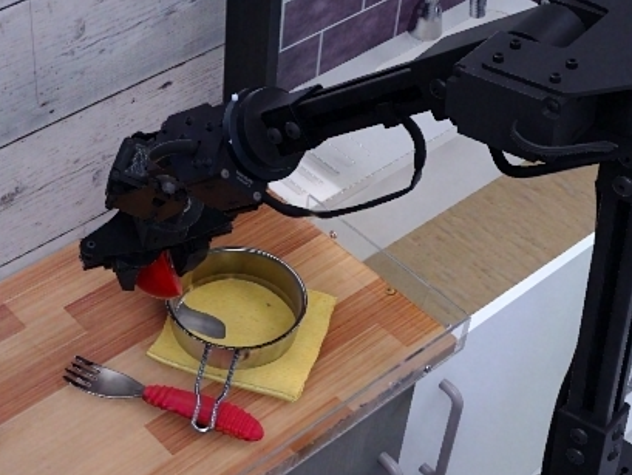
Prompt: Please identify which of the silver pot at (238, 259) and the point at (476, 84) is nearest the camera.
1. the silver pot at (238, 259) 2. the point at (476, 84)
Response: 2

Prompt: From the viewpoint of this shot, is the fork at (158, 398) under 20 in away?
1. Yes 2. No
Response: 2

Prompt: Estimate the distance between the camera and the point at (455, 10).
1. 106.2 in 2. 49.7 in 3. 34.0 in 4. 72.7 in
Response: 2

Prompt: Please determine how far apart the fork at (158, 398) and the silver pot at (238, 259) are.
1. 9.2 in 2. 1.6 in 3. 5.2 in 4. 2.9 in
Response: 3

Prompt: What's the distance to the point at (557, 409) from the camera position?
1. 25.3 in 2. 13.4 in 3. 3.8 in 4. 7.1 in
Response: 1

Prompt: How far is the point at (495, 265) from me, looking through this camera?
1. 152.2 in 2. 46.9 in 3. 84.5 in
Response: 2

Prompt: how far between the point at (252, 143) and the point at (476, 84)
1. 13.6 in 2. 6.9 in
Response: 2

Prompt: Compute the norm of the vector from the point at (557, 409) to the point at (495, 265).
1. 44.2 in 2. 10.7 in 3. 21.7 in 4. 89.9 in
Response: 3

